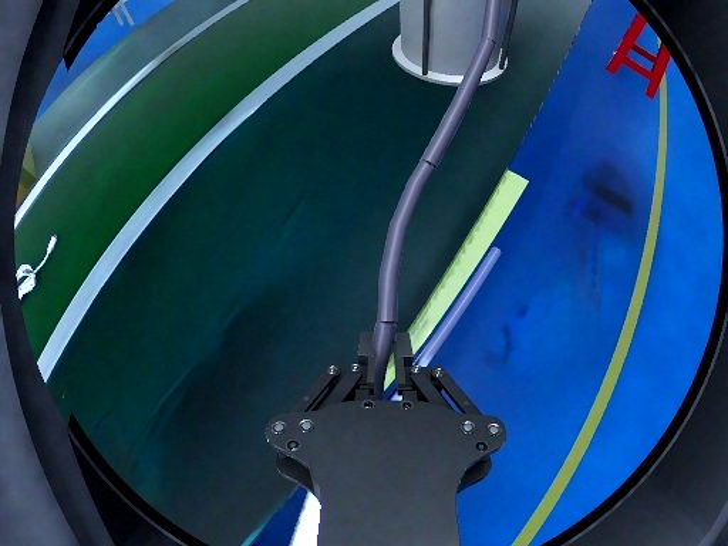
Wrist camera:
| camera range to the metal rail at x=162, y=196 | 14.7in. |
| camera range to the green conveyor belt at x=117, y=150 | 17.1in. |
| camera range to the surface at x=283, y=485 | 9.8in. |
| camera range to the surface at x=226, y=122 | 16.1in. |
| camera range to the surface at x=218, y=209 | 14.0in. |
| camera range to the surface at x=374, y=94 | 15.9in. |
